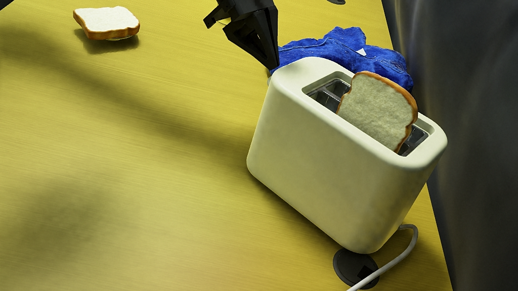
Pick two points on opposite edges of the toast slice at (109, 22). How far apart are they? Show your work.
True size ≈ 10.4 cm
Edge pixels: (79, 24), (139, 21)
Size in pixels = √((139 - 79)² + (24 - 21)²) = 60 px
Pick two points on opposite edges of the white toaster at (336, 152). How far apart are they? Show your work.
True size ≈ 21.8 cm
Edge pixels: (262, 108), (415, 200)
Size in pixels = √((415 - 262)² + (200 - 108)²) = 179 px
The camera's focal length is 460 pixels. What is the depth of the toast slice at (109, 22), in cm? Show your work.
Depth = focal length · true size / size in pixels = 460 · 10.4 / 60 = 79.7 cm
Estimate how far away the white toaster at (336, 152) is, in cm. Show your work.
Depth = focal length · true size / size in pixels = 460 · 21.8 / 179 = 56.0 cm
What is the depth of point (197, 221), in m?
0.585
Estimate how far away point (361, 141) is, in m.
0.513
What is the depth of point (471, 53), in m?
0.615
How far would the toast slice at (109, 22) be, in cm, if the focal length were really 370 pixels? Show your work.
Depth = focal length · true size / size in pixels = 370 · 10.4 / 60 = 64.1 cm
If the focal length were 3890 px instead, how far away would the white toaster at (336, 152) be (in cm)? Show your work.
Depth = focal length · true size / size in pixels = 3890 · 21.8 / 179 = 473.8 cm
